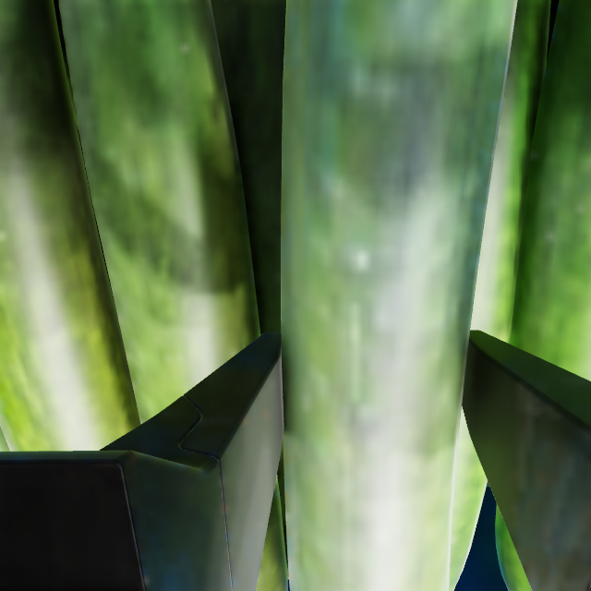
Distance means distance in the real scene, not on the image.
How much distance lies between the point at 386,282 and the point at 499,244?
0.059m

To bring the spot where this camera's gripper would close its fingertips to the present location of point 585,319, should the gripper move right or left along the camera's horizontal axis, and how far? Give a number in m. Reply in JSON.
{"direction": "right", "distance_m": 0.049}

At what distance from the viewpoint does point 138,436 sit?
66 millimetres

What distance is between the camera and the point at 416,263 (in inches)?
3.14

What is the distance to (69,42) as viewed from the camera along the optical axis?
0.102 meters

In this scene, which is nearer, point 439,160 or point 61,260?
point 439,160

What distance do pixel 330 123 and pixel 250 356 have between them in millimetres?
42

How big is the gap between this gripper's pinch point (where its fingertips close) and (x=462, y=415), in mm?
49

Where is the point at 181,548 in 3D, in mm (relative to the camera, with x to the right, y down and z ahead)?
(-11, 23, 50)

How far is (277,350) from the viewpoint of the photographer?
0.098 m

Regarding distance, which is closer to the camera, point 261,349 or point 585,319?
point 261,349

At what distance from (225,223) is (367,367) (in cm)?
4.8

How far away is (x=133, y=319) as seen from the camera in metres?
0.121

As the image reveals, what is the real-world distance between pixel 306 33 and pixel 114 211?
55mm

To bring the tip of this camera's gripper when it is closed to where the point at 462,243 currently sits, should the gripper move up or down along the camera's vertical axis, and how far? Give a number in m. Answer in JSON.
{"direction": "up", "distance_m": 0.020}

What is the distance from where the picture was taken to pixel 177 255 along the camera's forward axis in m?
0.112

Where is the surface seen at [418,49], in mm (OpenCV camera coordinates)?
(15, -31, 68)

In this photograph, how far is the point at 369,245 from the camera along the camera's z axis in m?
0.079

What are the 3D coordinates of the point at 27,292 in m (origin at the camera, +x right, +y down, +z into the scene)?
(-0.060, -0.001, 0.123)

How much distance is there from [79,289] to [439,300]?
3.43 inches

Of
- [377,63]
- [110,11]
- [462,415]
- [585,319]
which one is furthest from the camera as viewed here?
[462,415]

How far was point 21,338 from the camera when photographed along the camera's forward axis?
0.126 m

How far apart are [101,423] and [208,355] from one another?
4.2 centimetres

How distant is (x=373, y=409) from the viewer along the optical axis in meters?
0.089

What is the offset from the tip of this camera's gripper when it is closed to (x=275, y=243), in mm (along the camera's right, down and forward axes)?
(-19, -25, 19)

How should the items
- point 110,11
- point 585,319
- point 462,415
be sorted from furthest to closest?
point 462,415
point 585,319
point 110,11

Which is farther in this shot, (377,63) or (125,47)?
(125,47)
